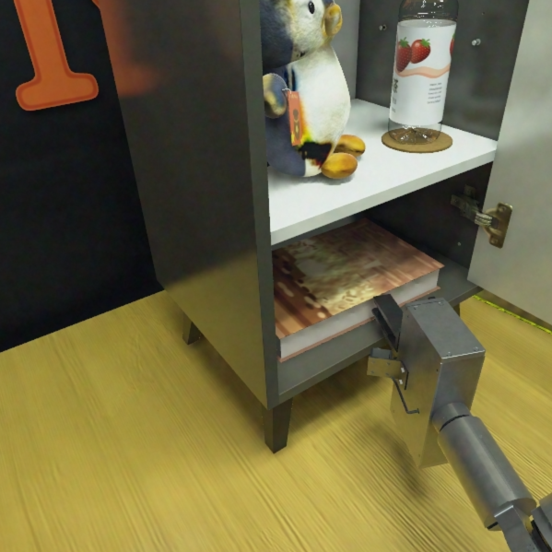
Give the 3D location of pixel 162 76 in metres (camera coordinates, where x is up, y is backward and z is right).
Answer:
(0.194, -0.480, -0.110)

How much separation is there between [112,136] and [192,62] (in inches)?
16.87

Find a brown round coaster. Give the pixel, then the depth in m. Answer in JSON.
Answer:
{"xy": [426, 147], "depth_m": 0.611}

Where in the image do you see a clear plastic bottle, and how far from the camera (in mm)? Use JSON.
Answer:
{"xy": [424, 5], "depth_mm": 532}

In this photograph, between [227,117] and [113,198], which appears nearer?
[227,117]

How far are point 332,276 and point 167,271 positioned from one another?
234mm

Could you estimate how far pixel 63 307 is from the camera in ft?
2.948

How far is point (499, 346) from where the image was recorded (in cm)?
79.7

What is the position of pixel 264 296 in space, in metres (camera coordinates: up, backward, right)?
(-0.019, -0.472, -0.010)

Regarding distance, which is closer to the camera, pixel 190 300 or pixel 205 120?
pixel 205 120

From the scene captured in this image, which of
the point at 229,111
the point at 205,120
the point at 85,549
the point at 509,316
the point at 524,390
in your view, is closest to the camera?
the point at 229,111

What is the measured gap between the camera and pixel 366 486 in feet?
1.993

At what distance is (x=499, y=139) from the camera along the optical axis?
598 mm

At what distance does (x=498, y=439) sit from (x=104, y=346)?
0.612 meters

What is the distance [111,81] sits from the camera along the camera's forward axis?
0.748 m

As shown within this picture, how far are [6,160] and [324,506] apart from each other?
0.639 m

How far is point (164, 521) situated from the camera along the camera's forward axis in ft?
1.912

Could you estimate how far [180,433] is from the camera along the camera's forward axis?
0.683 metres

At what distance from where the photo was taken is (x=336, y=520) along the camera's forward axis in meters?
0.575
